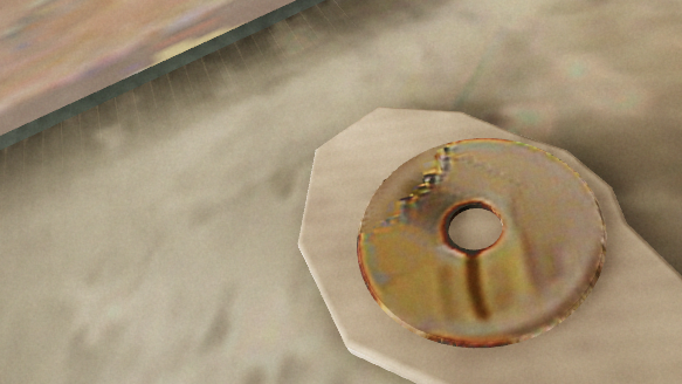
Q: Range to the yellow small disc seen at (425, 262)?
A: 146 mm or so.
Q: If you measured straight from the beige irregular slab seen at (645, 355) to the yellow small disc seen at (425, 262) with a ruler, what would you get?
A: Somewhere around 58 mm.
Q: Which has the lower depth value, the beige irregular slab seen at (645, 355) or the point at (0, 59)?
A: The beige irregular slab seen at (645, 355) is closer to the camera.
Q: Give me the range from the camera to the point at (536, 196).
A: I'd say 149 mm.
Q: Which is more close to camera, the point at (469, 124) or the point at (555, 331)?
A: The point at (555, 331) is in front.
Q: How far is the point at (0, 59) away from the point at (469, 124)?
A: Estimated: 170 mm.
